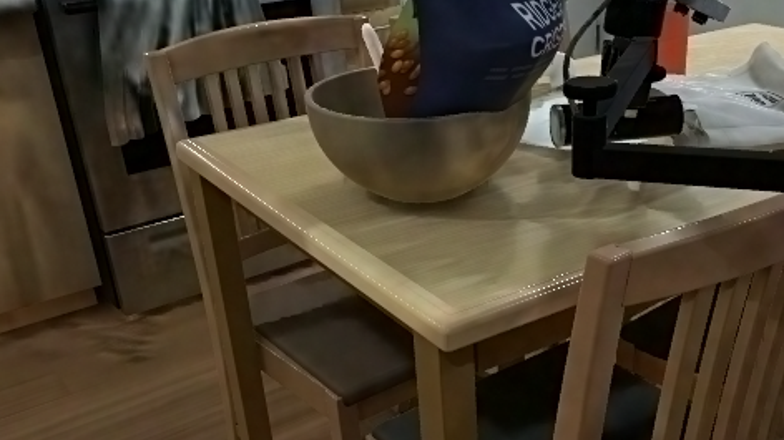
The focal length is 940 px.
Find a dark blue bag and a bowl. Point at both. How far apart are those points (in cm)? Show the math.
Dark blue bag: at (492, 58), depth ≈ 100.6 cm
Bowl: at (354, 118), depth ≈ 104.6 cm
Difference across the image ≈ 16.3 cm
Depth difference = 104.6 − 100.6 = 4.0 cm
Straight-line distance = √(difference across the image² + depth difference²) = √(16.3² + 4.0²) = 16.8 cm
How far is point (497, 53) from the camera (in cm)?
100.2
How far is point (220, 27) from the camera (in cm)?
231.0
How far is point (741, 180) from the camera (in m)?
0.675
